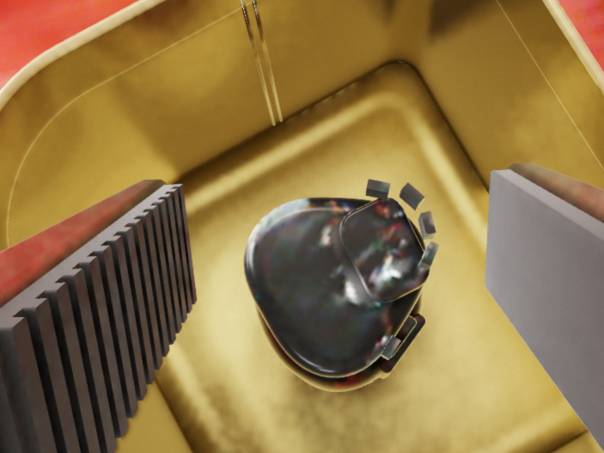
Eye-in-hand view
Going 3 centimetres along the direction the fingers point: short of pixel [564, 423] still? True or false?
True

Going 5 centimetres along the direction the fingers point: short of pixel [251, 279] still? True or false?
False

Going 4 centimetres along the direction the fingers point: short of the black cylinder still? True or false?
False

What lateral correction lines the TCP up with pixel [564, 423] in cm?
7 right

Report the horizontal and vertical correction that brings the gripper in line with the black cylinder. Answer in cm.
0 left, 2 down

Does the hand's line of travel pass pixel [251, 279] at a distance of 0.96 centimetres or less? True or false?
False

